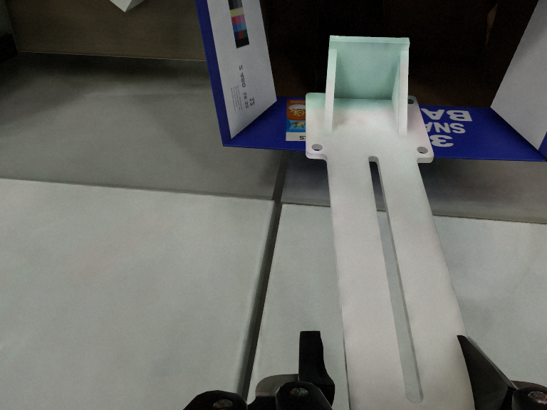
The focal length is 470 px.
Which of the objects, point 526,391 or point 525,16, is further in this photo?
point 525,16

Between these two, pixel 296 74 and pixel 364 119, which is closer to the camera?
pixel 364 119

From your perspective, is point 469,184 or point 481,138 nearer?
point 481,138

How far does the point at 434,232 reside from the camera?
182mm

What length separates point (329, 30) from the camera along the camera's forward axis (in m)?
0.435

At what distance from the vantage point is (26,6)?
53.8 cm

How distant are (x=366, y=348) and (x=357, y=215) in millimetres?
58

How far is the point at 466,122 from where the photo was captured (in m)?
0.368

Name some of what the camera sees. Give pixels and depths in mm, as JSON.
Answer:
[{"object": "white bracket", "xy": [367, 92], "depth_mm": 242}]

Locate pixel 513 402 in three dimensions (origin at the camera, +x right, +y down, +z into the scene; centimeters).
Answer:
(6.0, 4.9, 11.4)

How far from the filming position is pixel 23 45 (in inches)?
22.23

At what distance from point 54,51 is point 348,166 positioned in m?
0.492

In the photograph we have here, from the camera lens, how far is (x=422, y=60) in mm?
512

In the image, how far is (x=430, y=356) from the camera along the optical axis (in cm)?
14.6

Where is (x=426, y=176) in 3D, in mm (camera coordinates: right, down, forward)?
(137, -25, 411)

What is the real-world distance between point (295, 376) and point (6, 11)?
578 millimetres

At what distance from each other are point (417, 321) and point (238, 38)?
248 millimetres

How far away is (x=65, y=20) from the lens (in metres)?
0.542
